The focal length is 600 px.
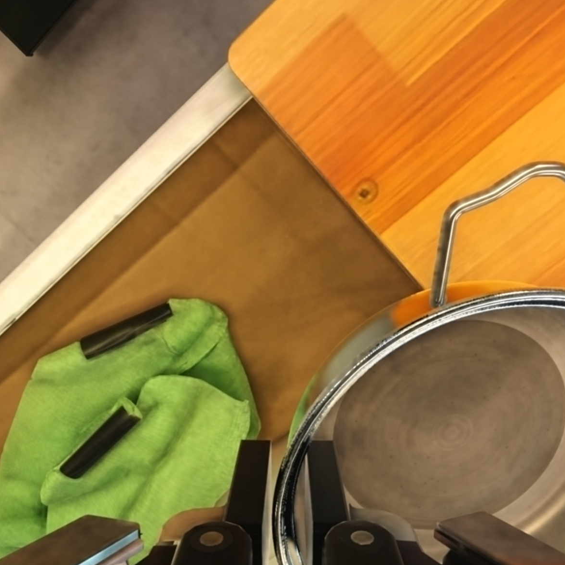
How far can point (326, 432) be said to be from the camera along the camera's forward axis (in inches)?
5.91

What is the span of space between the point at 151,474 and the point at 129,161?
158 mm

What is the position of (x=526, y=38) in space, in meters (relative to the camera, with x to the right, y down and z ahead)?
(0.072, -0.072, 0.177)

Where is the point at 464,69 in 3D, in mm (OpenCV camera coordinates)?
(55, -64, 181)

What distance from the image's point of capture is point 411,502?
160mm

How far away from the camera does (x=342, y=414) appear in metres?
0.15

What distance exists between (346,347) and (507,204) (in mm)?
96

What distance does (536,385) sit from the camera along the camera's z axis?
0.15 m

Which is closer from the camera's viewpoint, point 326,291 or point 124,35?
point 326,291

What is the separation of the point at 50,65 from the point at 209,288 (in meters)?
0.56

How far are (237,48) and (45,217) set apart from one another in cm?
67.4

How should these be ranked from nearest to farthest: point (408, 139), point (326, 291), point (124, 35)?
point (408, 139)
point (326, 291)
point (124, 35)

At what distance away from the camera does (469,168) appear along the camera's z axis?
190 mm

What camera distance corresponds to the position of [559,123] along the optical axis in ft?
0.61

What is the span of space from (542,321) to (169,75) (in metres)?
0.67

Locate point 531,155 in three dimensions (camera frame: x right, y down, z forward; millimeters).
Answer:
(79, -40, 188)

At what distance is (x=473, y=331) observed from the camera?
0.477 feet

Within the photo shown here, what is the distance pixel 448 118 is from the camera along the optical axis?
0.18 m

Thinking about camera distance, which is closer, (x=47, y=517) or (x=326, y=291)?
(x=326, y=291)

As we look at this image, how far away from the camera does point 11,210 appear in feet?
2.56

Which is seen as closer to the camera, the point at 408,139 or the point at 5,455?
the point at 408,139

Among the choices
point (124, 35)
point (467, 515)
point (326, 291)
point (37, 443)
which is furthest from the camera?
point (124, 35)

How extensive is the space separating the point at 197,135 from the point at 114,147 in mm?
595
